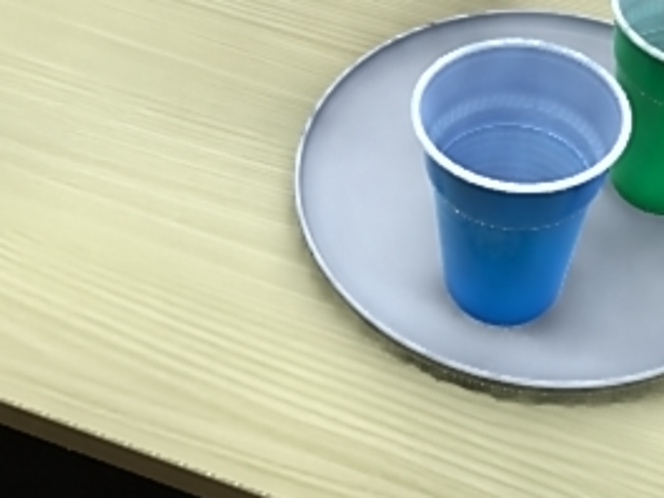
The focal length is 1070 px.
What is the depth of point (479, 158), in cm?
51.7
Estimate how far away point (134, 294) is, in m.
0.53
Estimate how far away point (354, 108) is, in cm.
61.0
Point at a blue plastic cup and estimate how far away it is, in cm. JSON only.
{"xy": [484, 111], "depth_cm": 49.9}
